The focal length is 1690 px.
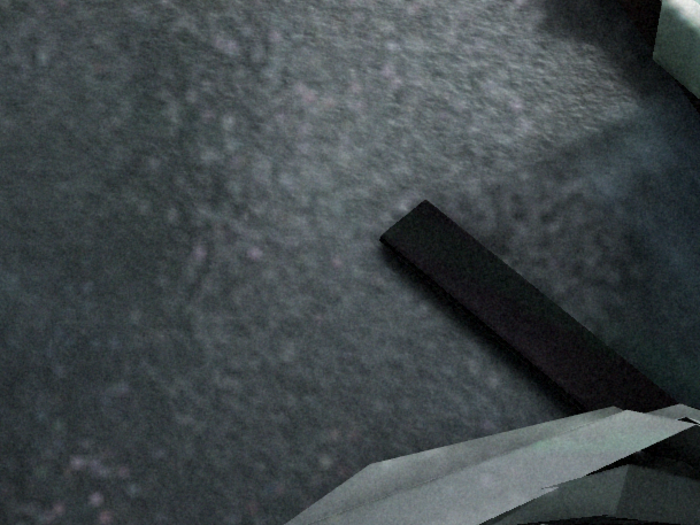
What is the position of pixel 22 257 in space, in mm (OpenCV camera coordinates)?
(-57, -1, 294)

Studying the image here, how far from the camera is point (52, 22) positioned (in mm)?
335

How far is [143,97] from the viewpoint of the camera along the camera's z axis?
1.052 ft

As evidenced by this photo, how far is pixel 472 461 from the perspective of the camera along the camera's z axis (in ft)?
0.74

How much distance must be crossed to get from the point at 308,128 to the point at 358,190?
0.02 metres

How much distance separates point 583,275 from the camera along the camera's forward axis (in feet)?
0.96

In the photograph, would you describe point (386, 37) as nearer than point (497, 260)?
No

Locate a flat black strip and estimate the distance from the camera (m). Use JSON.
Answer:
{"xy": [493, 302], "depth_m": 0.284}

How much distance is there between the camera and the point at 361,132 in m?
0.32

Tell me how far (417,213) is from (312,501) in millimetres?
61

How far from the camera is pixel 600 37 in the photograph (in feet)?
1.09

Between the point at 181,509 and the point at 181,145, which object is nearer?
the point at 181,509

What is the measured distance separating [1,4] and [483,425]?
137 mm

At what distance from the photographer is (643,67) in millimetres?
326

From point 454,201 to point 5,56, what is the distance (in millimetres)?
94

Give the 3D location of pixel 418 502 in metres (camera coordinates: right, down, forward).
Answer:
(0.009, 0.030, 0.213)

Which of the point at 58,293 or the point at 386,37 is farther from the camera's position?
the point at 386,37

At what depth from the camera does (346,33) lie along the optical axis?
1.091ft
